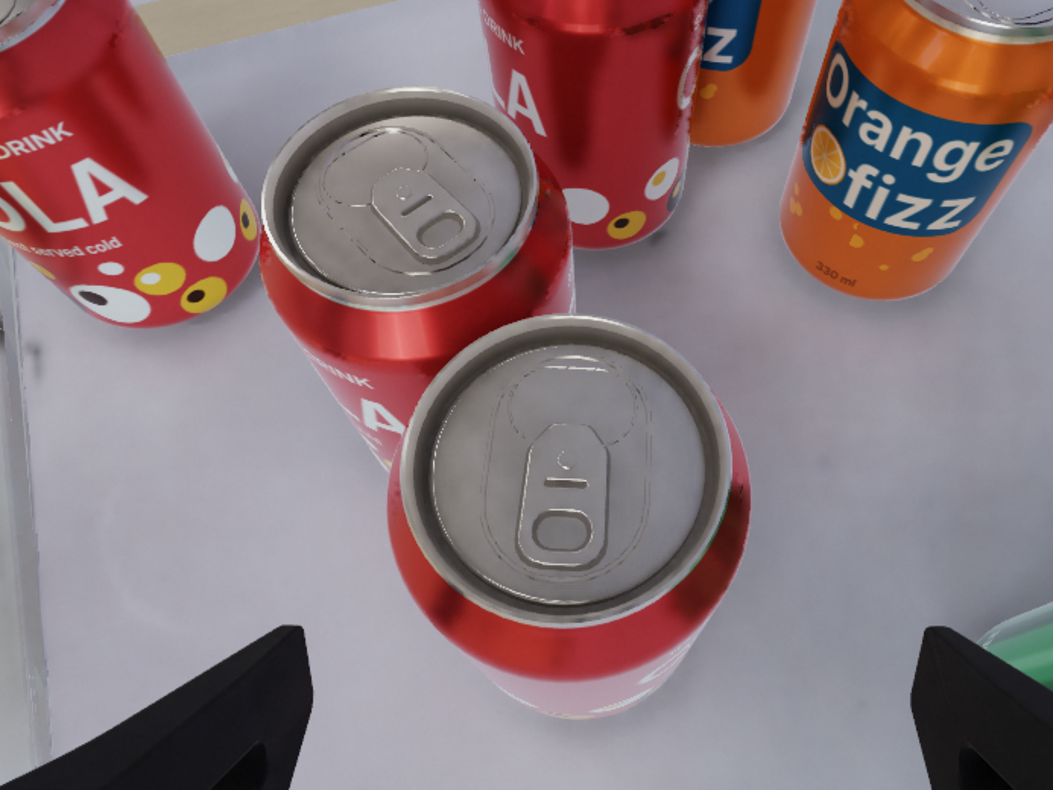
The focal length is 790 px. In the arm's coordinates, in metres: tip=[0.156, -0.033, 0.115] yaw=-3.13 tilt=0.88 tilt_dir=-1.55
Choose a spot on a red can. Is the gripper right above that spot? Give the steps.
Red can: at (567, 459)
Where the gripper would land: (606, 721)
Gap right in the image ≈ -0.008 m
Gap up in the image ≈ 0.033 m
Image right, in the arm's axes = (cos(yaw), sin(yaw)) = (cos(-3.13), sin(-3.13)) = (-1.000, -0.012)
Image up, in the arm's axes = (-sin(yaw), cos(yaw)) = (0.012, -1.000)
Move = gap right * image right + gap up * image up = -0.008 * (-1.000, -0.012) + 0.033 * (0.012, -1.000) = (0.008, -0.033) m
New position = tip + move = (0.156, -0.033) + (0.008, -0.033) = (0.164, -0.066) m
Length of the move = sqrt(0.008^2 + (-0.033)^2) = 0.034 m
Lined up (within 0.02 m)? 0.034 >= 0.02, so no
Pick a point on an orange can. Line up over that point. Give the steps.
Orange can: at (889, 145)
Where the gripper would land: (606, 721)
Gap right in the image ≈ 0.073 m
Gap up in the image ≈ 0.138 m
Image right, in the arm's axes = (cos(yaw), sin(yaw)) = (cos(-3.13), sin(-3.13)) = (-1.000, -0.012)
Image up, in the arm's axes = (-sin(yaw), cos(yaw)) = (0.012, -1.000)
Move = gap right * image right + gap up * image up = 0.073 * (-1.000, -0.012) + 0.138 * (0.012, -1.000) = (-0.071, -0.139) m
New position = tip + move = (0.156, -0.033) + (-0.071, -0.139) = (0.085, -0.172) m
Length of the move = sqrt((-0.071)^2 + (-0.139)^2) = 0.156 m
Lined up before moving (within 0.02 m)? 0.156 >= 0.02, so no
